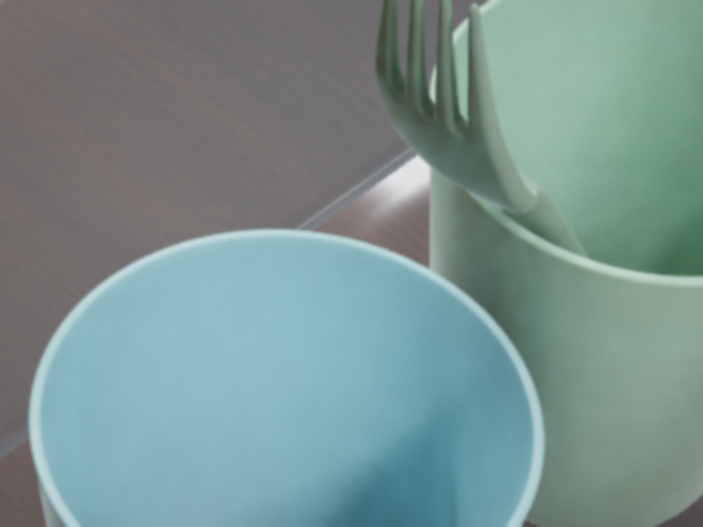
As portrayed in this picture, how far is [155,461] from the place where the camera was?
1.356 feet

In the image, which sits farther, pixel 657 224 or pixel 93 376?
pixel 657 224

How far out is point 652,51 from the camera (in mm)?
452

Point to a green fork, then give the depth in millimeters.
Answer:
[474, 152], 358 millimeters

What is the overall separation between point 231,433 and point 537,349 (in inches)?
2.10

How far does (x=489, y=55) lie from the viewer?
0.439m

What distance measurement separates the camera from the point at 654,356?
0.408 metres

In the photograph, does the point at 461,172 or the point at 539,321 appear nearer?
the point at 461,172

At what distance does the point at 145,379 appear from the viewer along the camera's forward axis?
1.310 feet

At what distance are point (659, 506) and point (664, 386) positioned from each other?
0.044 metres

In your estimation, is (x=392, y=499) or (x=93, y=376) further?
(x=392, y=499)

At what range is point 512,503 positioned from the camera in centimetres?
37.2

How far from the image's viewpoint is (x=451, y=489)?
1.323 ft

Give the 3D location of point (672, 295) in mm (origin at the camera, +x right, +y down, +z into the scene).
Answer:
(51, 5, 394)

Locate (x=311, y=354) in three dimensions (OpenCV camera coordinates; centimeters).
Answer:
(-0.6, 1.5, 40.7)

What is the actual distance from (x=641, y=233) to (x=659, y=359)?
2.89 inches

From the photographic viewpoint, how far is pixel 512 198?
366mm
